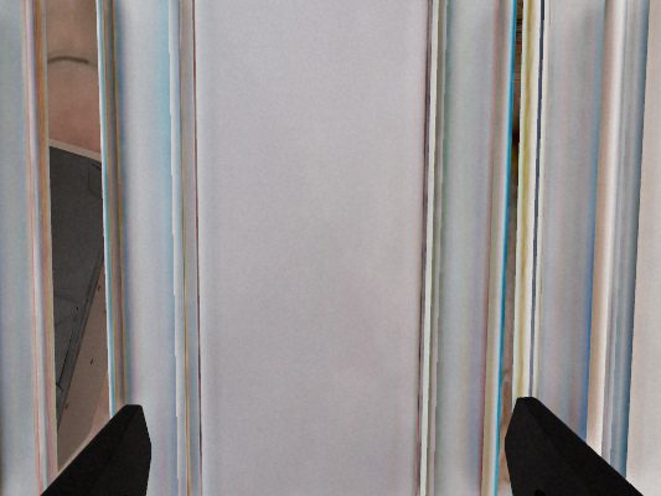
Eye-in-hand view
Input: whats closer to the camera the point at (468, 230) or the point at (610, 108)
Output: the point at (610, 108)
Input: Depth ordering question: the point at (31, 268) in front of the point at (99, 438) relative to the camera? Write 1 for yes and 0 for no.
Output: 0
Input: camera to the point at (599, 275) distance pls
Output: 0.112m
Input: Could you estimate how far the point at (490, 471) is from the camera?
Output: 0.134m
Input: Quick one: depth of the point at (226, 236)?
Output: 0.105m
